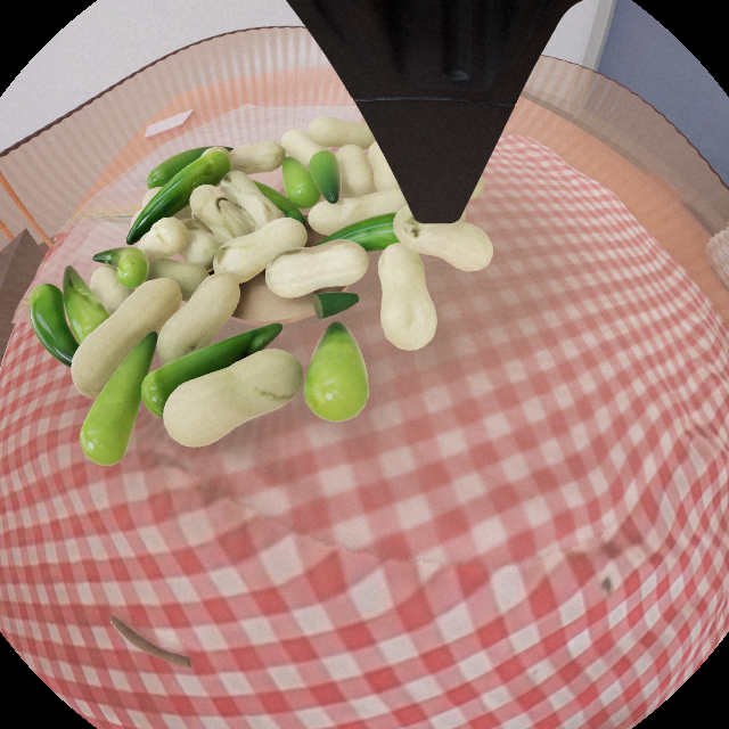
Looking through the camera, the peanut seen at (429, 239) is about 83 mm away.
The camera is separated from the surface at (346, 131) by 119 mm.
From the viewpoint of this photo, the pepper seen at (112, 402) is 55 mm away.
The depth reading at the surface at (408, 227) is 82 mm.
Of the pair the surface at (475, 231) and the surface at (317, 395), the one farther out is the surface at (475, 231).
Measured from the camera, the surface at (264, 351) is 71 mm away.
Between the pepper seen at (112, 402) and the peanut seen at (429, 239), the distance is 93 mm.
